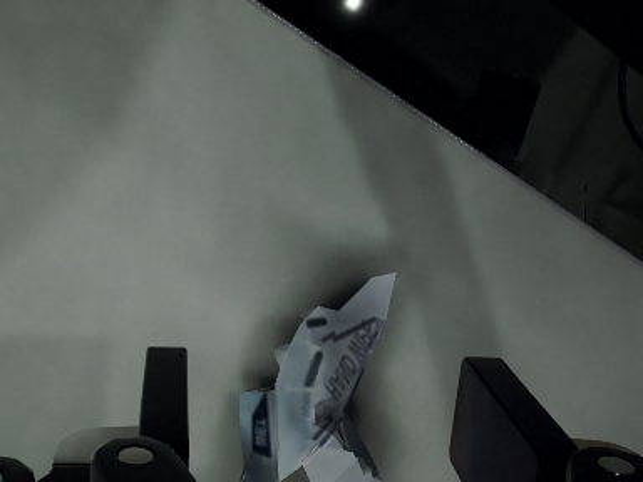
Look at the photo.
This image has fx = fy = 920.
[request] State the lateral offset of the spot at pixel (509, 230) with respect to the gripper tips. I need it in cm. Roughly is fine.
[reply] Right: 5cm.
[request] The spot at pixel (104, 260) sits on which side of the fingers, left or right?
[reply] Left.
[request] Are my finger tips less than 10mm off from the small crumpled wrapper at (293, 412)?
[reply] No.
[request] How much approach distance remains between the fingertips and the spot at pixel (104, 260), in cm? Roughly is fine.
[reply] Approx. 4cm.
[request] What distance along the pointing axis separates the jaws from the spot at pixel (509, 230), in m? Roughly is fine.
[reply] Approx. 0.04m.
